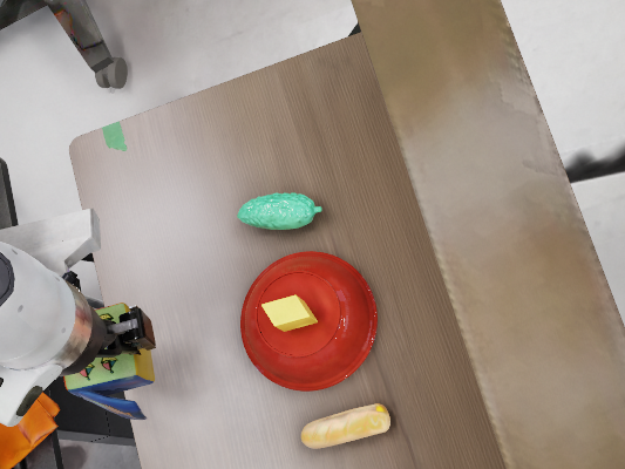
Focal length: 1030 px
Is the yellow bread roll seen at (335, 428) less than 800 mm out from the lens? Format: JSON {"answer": false}
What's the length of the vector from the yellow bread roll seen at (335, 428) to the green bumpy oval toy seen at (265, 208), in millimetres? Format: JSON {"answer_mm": 258}
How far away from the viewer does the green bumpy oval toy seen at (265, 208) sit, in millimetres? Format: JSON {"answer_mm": 1168}
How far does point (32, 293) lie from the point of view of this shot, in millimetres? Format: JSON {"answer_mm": 774}
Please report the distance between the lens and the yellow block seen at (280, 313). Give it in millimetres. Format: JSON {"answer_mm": 1083}
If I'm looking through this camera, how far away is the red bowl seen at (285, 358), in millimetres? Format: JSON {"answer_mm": 1114}
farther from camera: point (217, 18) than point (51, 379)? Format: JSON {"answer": true}
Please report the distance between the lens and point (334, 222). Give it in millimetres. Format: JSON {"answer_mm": 1189}
